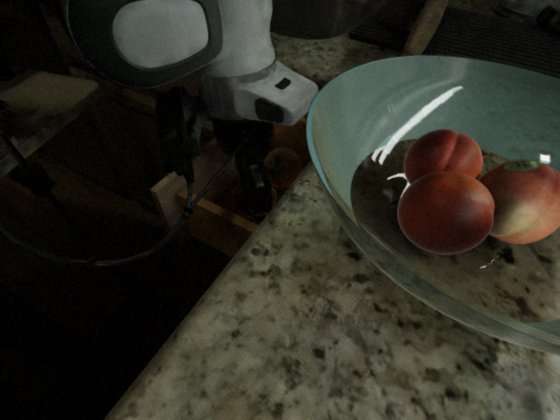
Operator: Please compute the straight-line distance between the point at (x=406, y=25) and the wooden-handled utensil @ (x=432, y=20).
A) 0.068 m B) 0.035 m
Robot: A
Operator: What distance is the point at (x=349, y=340) from the camera at?
A) 0.146 m B) 0.223 m C) 0.062 m D) 0.095 m
Robot: B
Operator: Please tell me the depth of the red fruit @ (x=431, y=226) as seen from the camera.
A) 0.102 m B) 0.153 m C) 0.340 m D) 0.228 m
Robot: D
Operator: the point at (x=24, y=163) vs the wooden-handled utensil @ (x=432, y=20), which is further away
A) the wooden-handled utensil @ (x=432, y=20) B) the point at (x=24, y=163)
Robot: A
Operator: Camera-to-point at (x=276, y=412) range?
A) 0.193 m B) 0.603 m C) 1.065 m D) 0.341 m
Robot: A
Operator: Of the point at (x=156, y=278) and the point at (x=543, y=372), which one is farther from the camera?
A) the point at (x=156, y=278) B) the point at (x=543, y=372)
Robot: A
